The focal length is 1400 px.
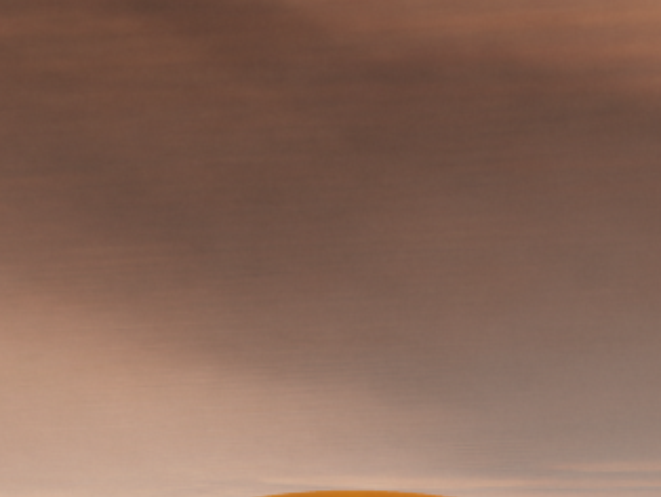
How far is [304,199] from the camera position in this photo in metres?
0.19

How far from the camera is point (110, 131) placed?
0.17 m

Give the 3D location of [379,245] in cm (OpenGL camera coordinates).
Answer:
(0.7, 0.0, -19.9)

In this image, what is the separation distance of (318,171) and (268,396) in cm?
8.5

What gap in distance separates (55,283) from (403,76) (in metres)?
0.07

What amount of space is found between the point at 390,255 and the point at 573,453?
10.4cm

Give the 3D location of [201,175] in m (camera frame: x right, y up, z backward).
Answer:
(-0.016, 0.009, -0.181)

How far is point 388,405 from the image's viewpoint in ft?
0.85

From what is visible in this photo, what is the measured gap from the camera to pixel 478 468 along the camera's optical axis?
0.973 feet

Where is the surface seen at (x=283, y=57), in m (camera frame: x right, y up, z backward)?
(-0.005, 0.021, -0.157)

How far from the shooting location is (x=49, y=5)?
0.487 ft

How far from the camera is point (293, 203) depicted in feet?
0.62

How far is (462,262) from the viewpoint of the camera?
204 mm

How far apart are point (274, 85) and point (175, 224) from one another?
38 mm

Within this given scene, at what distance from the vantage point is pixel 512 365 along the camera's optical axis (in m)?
0.24

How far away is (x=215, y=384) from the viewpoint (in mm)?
250
